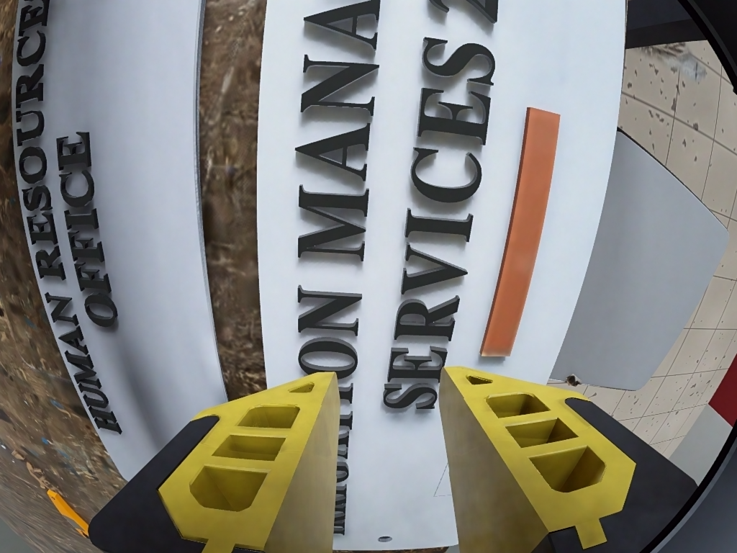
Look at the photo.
**Question:** Tell me the distance from the viewpoint to the yellow utility knife seen at (59, 502).
(1) 7.1 cm
(2) 57.7 cm
(3) 28.7 cm
(4) 14.3 cm
**Answer:** (3)

**Question:** If I drew a straight line from the yellow utility knife seen at (59, 502) to the point at (401, 320), how long would it be?
(1) 88.5 cm
(2) 30.0 cm
(3) 151.9 cm
(4) 51.5 cm
**Answer:** (4)

**Question:** Which would the camera see as farther away: the point at (665, 518) or the point at (460, 274)?
(1) the point at (460, 274)
(2) the point at (665, 518)
**Answer:** (1)

**Question:** So how much further back is the point at (383, 412) than the point at (266, 47), then?
(1) 9.8 cm
(2) 6.1 cm
**Answer:** (2)

**Question:** The point at (401, 320) or the point at (83, 367), which one's closer?
(1) the point at (83, 367)
(2) the point at (401, 320)
**Answer:** (2)

**Question:** Depth of the point at (290, 523) from the viewer?
(1) 1.4 cm
(2) 2.5 cm
(3) 4.4 cm
(4) 7.7 cm
**Answer:** (3)

